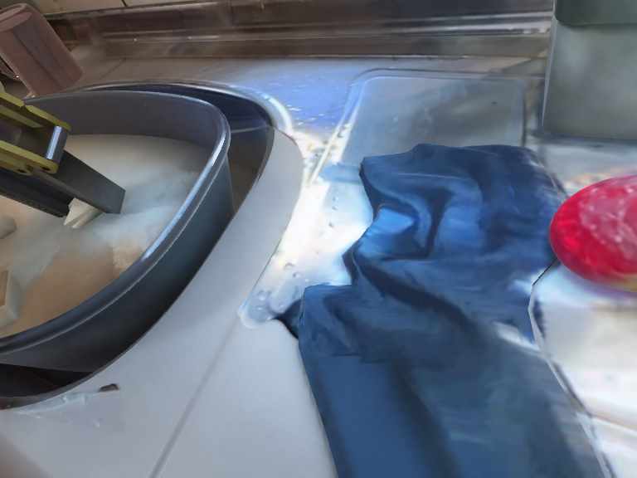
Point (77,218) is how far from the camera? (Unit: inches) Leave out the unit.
10.9
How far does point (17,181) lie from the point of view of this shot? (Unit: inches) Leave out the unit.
10.1
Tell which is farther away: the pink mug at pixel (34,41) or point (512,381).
pink mug at pixel (34,41)
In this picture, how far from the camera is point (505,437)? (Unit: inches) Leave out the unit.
5.5
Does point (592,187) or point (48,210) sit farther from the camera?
point (48,210)
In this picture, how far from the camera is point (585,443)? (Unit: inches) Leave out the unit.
5.4
